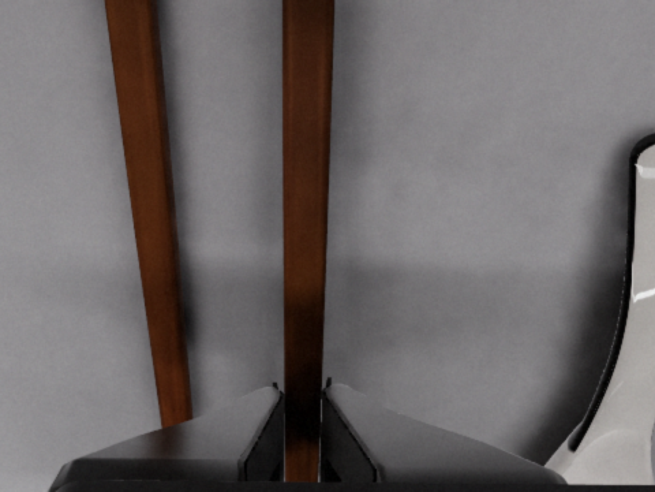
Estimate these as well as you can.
(1) Depth reading at the brown wooden chopstick at (303,155)? Reply in plain English.
Solution: In this image, the depth of the brown wooden chopstick at (303,155) is roughly 0.120 metres.
(2) Depth reading at pixel (309,394)? Reply in plain English.
Solution: The scene depth at pixel (309,394) is 0.147 metres.
(3) Find the depth of pixel (614,357). Reply in plain English.
Solution: The scene depth at pixel (614,357) is 0.154 metres.
